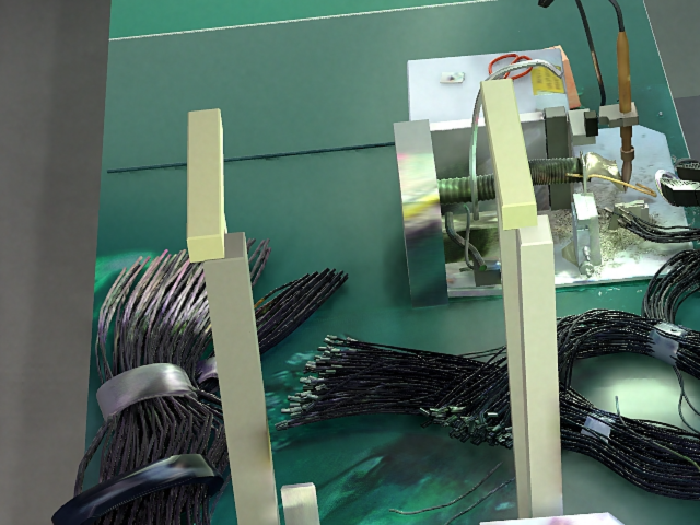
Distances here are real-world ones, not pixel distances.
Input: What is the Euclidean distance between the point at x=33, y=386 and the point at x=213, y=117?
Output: It comes to 2.14 meters.
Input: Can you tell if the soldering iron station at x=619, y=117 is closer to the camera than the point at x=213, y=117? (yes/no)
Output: no
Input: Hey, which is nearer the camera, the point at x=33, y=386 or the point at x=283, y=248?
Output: The point at x=283, y=248 is closest.
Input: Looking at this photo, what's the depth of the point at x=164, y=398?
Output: About 3.51 meters from the camera.
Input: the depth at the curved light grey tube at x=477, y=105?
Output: Maybe 3.64 meters.
